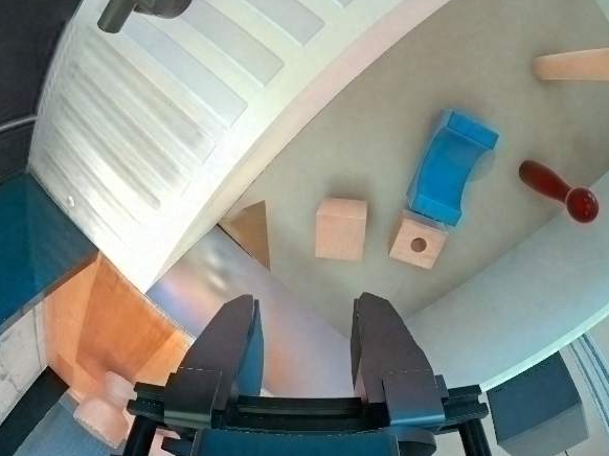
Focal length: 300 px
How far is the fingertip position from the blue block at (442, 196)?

108 millimetres away.

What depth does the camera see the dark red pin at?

About 96 millimetres.

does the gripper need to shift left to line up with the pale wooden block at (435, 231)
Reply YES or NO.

NO.

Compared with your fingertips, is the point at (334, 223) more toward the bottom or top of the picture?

The point at (334, 223) is nearer the top of the picture than the fingertips.

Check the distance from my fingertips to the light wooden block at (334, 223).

Around 75 millimetres, I'd say.

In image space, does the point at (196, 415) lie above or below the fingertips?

The point at (196, 415) appears below the fingertips in the picture.

